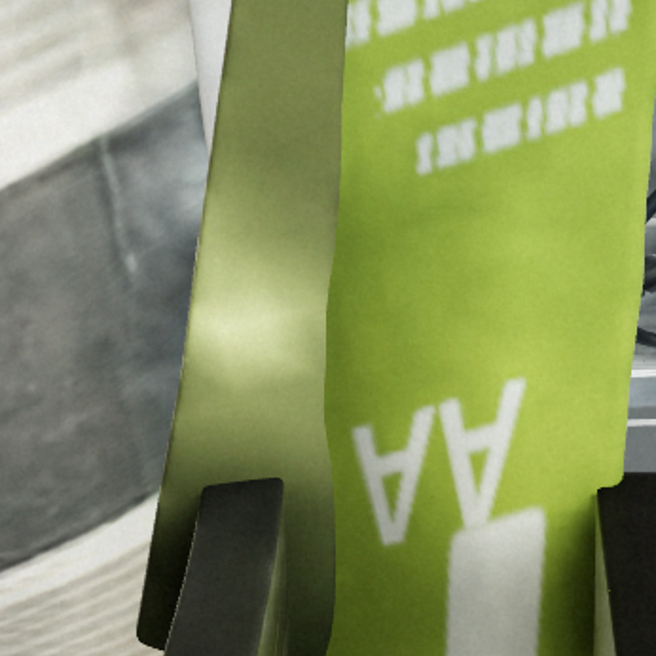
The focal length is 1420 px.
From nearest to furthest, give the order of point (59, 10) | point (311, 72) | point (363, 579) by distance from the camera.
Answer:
point (311, 72)
point (363, 579)
point (59, 10)

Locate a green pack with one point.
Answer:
(395, 300)

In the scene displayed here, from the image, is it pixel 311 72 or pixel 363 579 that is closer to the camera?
pixel 311 72

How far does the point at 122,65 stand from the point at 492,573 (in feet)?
0.432

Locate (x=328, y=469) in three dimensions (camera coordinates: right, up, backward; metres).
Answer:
(0.000, -0.013, -0.130)

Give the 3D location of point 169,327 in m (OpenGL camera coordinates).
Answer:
(-0.028, 0.000, -0.256)

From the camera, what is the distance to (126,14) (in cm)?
23.2

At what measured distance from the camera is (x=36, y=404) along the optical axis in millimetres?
244

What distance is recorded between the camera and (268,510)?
4.96 inches

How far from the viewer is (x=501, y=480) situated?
0.417 ft

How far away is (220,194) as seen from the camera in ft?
0.380

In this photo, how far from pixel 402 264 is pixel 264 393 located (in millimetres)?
17

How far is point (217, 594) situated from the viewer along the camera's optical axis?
0.386ft

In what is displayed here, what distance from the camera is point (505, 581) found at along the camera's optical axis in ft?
0.434

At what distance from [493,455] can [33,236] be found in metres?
0.128

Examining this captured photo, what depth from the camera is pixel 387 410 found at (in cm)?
12.6

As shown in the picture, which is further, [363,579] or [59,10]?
[59,10]
